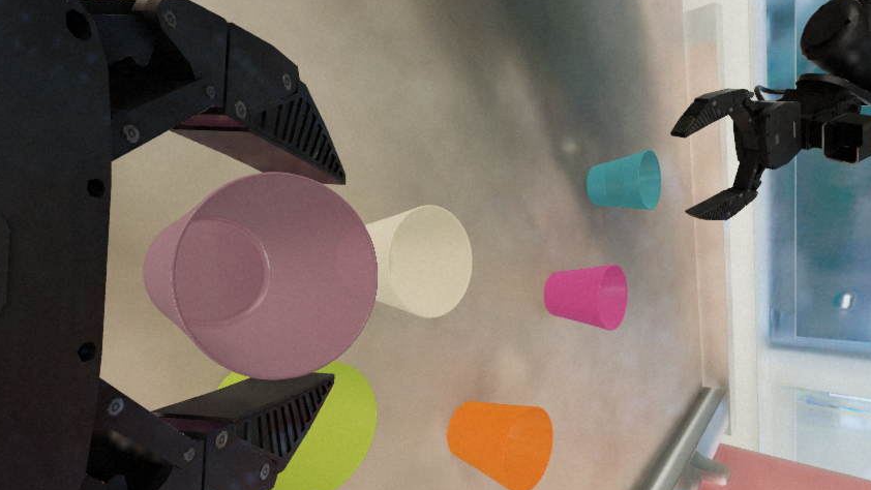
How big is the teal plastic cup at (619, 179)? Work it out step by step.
Real size ≈ 10.7 cm
Endpoints: (586, 179), (660, 179)
Size in pixels = 660 - 586 = 74 px
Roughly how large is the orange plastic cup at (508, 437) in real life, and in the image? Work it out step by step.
Real size ≈ 10.5 cm
Endpoints: (459, 406), (548, 463)
Size in pixels = sqrt((548 - 459)^2 + (463 - 406)^2) = 106 px
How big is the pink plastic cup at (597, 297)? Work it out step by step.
Real size ≈ 10.7 cm
Endpoints: (544, 297), (627, 297)
Size in pixels = 627 - 544 = 83 px
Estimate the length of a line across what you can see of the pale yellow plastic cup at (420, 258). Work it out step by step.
Real size ≈ 8.2 cm
Endpoints: (414, 209), (429, 318)
Size in pixels = sqrt((429 - 414)^2 + (318 - 209)^2) = 110 px
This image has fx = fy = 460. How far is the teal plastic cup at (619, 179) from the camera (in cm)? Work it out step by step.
Depth = focal length * real size / size in pixels = 460 * 10.7 / 74 = 66.5 cm
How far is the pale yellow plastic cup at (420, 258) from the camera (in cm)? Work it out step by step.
Depth = focal length * real size / size in pixels = 460 * 8.2 / 110 = 34.3 cm
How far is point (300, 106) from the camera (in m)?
0.15
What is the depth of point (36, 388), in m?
0.06
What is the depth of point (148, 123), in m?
0.09
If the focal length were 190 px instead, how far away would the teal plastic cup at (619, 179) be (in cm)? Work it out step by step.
Depth = focal length * real size / size in pixels = 190 * 10.7 / 74 = 27.5 cm
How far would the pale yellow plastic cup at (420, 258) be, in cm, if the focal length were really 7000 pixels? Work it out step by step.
Depth = focal length * real size / size in pixels = 7000 * 8.2 / 110 = 521.8 cm
